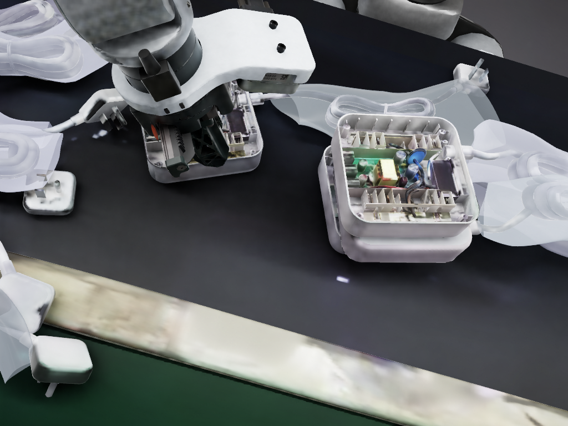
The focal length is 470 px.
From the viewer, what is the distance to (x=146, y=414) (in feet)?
1.087

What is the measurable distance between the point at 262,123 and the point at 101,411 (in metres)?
0.283

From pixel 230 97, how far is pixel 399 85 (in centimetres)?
27.1

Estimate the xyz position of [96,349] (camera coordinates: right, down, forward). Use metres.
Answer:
(-0.138, 0.100, 0.346)

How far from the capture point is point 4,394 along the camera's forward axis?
0.323 m

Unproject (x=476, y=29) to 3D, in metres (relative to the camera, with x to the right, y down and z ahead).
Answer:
(0.262, -0.251, 0.642)

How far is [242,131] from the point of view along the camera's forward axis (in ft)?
1.403

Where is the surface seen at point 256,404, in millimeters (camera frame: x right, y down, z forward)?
(-20, 141, 346)

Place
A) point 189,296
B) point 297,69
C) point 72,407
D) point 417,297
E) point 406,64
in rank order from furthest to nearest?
point 406,64, point 417,297, point 189,296, point 72,407, point 297,69

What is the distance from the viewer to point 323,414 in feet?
1.148

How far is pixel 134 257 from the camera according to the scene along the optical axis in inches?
14.93

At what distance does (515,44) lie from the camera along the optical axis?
1745 mm

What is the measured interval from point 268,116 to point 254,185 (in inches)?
3.20

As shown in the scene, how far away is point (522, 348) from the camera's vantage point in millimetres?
396

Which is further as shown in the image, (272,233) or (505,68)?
(505,68)

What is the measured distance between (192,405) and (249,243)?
5.28 inches

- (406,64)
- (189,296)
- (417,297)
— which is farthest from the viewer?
(406,64)

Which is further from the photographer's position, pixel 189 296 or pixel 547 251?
pixel 547 251

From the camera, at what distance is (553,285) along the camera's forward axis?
1.406 ft

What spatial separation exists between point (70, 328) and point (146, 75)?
201 mm

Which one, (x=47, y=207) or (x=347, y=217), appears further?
(x=47, y=207)

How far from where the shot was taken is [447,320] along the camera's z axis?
0.397 meters

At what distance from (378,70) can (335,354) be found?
0.316 meters
